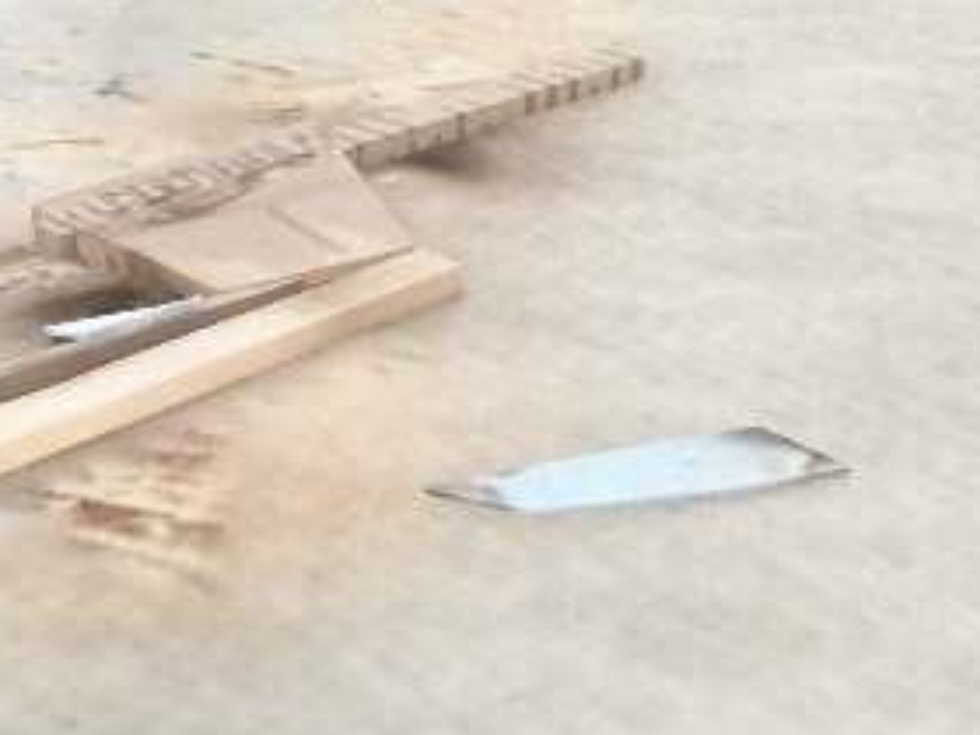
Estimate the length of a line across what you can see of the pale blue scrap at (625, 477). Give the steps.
Physical span: about 11.8 cm
Edge pixels: (466, 503), (812, 448)
Span in pixels = sqrt((812 - 466)^2 + (503 - 448)^2) = 350 px
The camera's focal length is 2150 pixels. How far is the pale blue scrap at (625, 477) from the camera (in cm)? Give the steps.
Distance from the camera = focal length * physical span / span in pixels = 2150 * 11.8 / 350 = 72.5 cm
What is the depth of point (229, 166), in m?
0.882
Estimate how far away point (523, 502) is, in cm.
67.2
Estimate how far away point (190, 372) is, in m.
0.728
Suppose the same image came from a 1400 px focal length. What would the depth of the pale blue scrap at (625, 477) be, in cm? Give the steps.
Distance from the camera = focal length * physical span / span in pixels = 1400 * 11.8 / 350 = 47.2 cm
